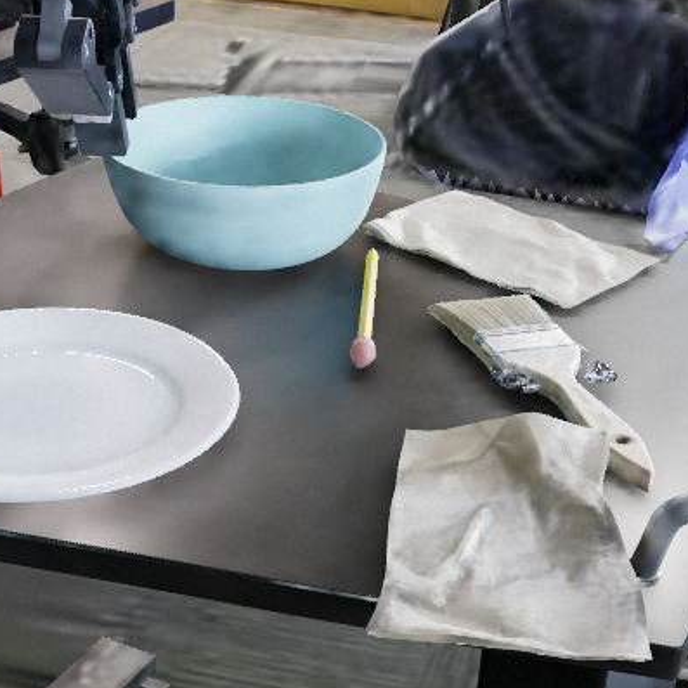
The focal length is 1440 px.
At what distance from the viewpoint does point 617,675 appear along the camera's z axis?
2.224ft

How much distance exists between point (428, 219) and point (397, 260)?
0.061 meters

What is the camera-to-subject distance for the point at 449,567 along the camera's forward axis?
1.926 ft

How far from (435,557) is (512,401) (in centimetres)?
16.2

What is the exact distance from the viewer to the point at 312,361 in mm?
771

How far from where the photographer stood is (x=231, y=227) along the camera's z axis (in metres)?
0.820

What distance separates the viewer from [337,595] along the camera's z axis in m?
0.589

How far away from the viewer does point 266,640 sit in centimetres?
166.1

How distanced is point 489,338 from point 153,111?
292mm

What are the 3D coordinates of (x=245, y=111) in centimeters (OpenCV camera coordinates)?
(-6.4, -15.1, 95.8)

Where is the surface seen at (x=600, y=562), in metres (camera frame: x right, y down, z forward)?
(0.107, 0.091, 0.592)

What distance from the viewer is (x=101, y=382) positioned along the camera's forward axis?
73.4 centimetres

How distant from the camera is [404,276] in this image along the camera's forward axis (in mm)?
876

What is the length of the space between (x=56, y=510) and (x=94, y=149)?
0.162 m

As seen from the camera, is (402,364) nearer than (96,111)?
No

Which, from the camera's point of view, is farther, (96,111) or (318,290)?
(318,290)

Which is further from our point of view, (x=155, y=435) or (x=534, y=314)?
(x=534, y=314)

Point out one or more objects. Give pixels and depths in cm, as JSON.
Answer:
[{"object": "paintbrush", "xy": [529, 344], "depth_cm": 76.9}, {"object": "beige rectangular sheet", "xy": [451, 240], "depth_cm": 92.2}, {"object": "teal bowl", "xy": [278, 207], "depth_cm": 81.4}, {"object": "white plate", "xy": [116, 421], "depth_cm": 69.8}, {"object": "beige crumpled sheet", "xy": [503, 550], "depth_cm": 60.7}]
